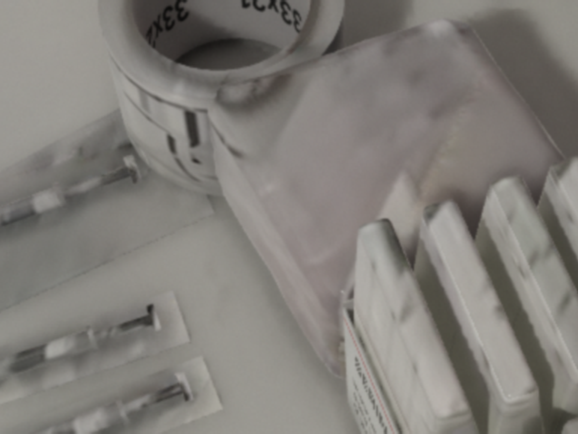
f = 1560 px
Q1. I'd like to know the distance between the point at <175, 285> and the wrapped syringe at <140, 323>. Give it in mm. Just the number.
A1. 27

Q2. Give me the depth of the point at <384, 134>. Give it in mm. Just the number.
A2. 612

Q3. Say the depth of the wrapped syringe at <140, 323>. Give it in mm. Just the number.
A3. 659

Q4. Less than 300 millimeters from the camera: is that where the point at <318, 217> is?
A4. No.

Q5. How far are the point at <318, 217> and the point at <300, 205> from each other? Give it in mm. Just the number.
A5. 9

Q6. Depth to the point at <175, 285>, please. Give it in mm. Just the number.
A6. 678

